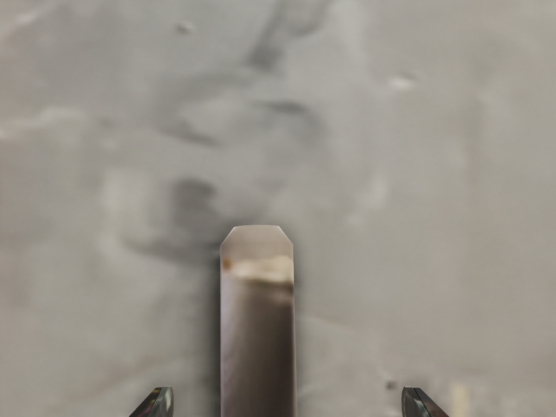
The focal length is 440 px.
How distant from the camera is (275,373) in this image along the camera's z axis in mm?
86

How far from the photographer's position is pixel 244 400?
0.085 m

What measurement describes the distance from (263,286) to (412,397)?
3.4cm

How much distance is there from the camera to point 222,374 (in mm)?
90

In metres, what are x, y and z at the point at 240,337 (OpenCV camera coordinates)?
(-0.007, 0.025, 0.087)

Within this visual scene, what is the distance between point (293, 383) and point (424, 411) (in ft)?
0.086

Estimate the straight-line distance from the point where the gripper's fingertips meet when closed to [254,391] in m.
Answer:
0.007

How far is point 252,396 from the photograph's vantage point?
8.5 centimetres

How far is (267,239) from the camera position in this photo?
9.0 cm

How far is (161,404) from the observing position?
0.256 feet

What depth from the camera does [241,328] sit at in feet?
0.285

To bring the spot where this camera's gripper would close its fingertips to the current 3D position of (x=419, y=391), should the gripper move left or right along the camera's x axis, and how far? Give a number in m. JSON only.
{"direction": "right", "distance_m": 0.024}

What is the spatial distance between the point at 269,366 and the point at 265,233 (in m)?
0.026

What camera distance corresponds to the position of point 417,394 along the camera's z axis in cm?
8.1

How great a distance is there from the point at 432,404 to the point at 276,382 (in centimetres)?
2.9

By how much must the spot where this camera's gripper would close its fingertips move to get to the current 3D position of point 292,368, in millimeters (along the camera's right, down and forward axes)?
(1, -4, 3)

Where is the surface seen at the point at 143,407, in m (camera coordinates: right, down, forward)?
(-0.023, 0.034, 0.076)

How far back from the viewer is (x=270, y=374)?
3.37 inches

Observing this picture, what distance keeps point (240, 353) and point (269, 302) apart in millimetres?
11

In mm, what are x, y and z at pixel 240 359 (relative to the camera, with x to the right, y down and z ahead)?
(-7, 30, 86)
